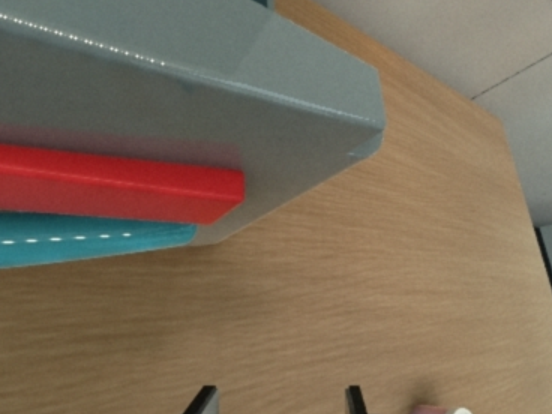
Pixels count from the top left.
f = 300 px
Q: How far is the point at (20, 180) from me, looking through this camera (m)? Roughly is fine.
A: 0.08 metres.
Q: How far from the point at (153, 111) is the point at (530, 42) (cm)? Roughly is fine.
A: 75 centimetres.
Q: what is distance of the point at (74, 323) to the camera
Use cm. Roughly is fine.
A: 21 centimetres.
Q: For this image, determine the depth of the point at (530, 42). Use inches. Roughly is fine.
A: 21 inches.
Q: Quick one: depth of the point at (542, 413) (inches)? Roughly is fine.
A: 17 inches.
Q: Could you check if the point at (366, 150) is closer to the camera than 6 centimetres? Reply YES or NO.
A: NO.
